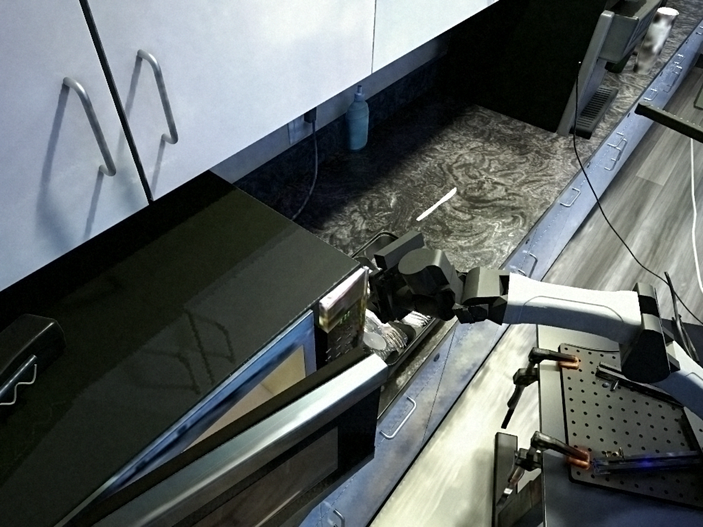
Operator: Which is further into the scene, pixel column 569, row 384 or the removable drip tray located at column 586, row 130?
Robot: The removable drip tray located at column 586, row 130.
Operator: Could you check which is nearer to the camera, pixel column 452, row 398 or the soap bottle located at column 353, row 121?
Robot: The soap bottle located at column 353, row 121.
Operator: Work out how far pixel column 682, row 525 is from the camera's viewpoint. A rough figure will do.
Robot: 0.9 m.
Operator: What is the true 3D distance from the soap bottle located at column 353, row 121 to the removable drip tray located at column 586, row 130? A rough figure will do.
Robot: 0.8 m.
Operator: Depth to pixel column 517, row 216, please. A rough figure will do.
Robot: 1.3 m.
